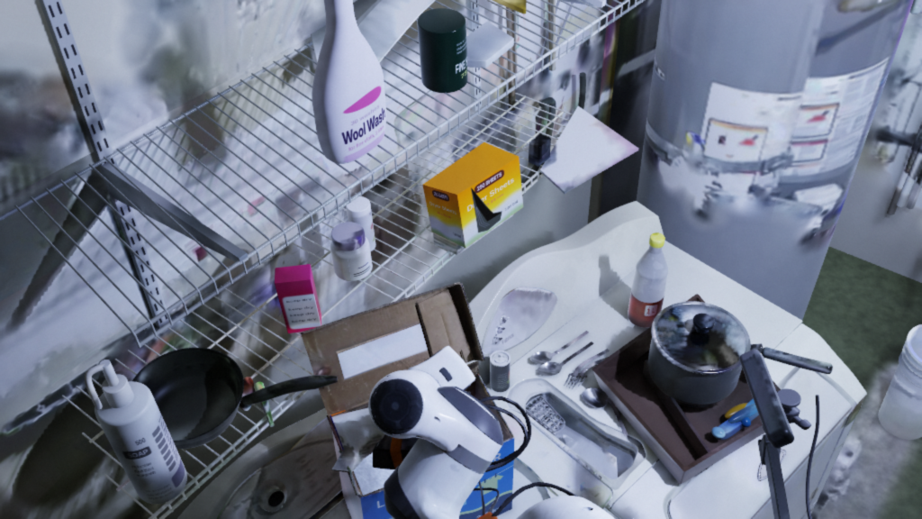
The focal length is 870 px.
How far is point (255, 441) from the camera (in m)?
2.017
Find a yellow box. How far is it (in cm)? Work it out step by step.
Pixel: (489, 192)
Opposite edges: (430, 225), (519, 164)
Size in the image = √((519 - 430)² + (225 - 164)²) = 108 px
Actual size ≈ 21.7 cm
Distance = focal length · actual size / size in the image = 870 · 21.7 / 108 = 174.8 cm
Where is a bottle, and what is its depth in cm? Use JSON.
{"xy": [653, 262], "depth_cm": 186.4}
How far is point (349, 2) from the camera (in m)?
1.186
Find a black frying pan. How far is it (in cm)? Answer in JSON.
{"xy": [201, 384], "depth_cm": 151.7}
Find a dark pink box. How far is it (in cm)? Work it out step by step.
Pixel: (296, 306)
Opposite edges: (279, 302), (316, 293)
Size in the image = √((316 - 279)² + (302 - 293)²) = 38 px
Actual size ≈ 6.8 cm
Distance = focal length · actual size / size in the image = 870 · 6.8 / 38 = 155.7 cm
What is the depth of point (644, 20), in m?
2.960
